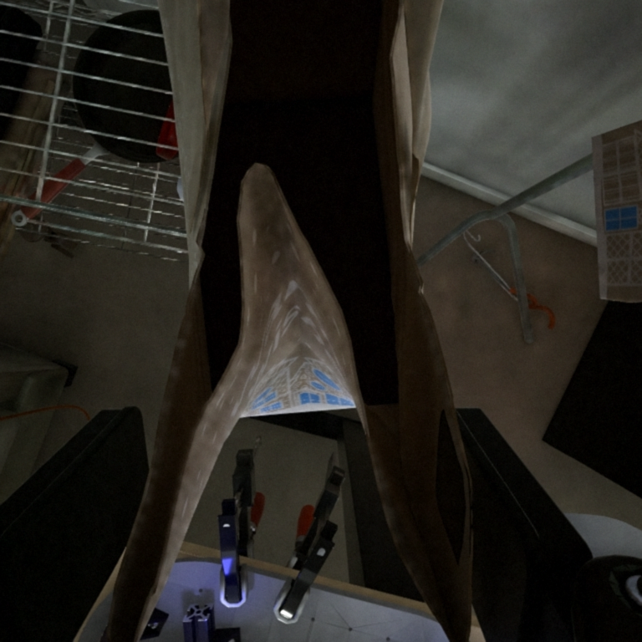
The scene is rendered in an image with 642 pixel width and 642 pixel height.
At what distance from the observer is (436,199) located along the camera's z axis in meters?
1.476

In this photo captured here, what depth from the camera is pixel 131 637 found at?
71 mm

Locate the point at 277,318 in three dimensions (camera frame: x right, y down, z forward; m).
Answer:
(-0.016, -0.001, 0.160)

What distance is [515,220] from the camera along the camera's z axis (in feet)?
4.840

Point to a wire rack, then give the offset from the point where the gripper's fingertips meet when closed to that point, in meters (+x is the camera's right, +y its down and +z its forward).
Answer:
(37, 226), offset (-0.854, -0.312, 1.226)

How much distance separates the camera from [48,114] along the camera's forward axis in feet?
2.516

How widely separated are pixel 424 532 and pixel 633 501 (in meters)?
1.831

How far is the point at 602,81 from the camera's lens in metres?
0.774

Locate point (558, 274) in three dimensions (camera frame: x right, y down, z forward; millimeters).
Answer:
(810, -158, 1479)

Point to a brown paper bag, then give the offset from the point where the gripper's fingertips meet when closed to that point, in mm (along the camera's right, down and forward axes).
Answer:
(334,263), offset (18, -79, 324)

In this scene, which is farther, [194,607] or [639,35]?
[639,35]

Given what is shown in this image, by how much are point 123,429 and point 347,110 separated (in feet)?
1.362

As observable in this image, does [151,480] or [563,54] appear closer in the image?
[151,480]

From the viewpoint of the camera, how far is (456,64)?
88.2 centimetres

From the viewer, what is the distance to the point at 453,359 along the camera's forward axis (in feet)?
4.884

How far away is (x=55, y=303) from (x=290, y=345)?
155.3 cm

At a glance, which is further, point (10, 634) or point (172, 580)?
point (172, 580)

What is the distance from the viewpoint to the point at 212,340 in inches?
15.92

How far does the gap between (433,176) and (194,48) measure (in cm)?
143.6
